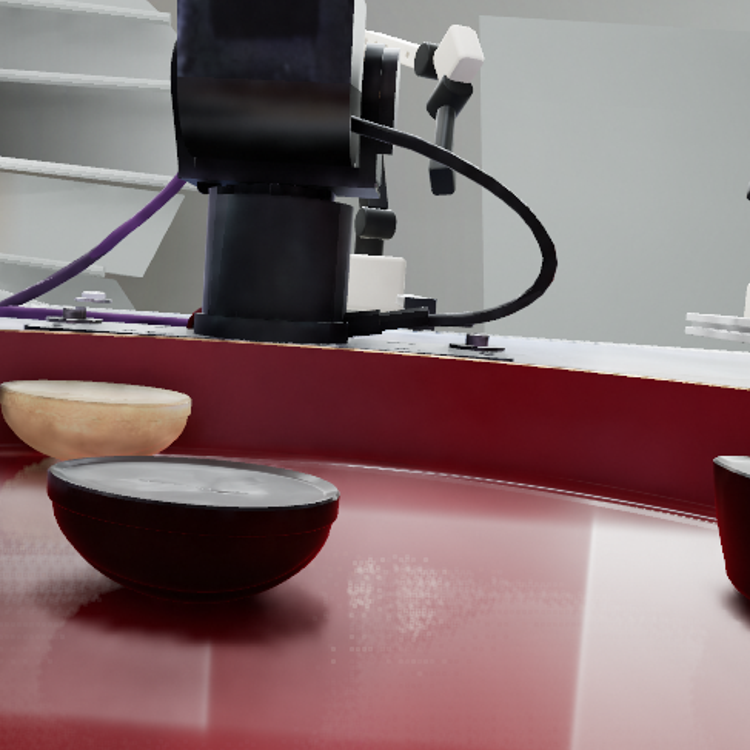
the dark oval chocolate near column 205, row 547 → the cream oval chocolate near column 34, row 418 length: 88 millimetres
the dark oval chocolate near column 205, row 547 tip-to-tip length: 33 millimetres
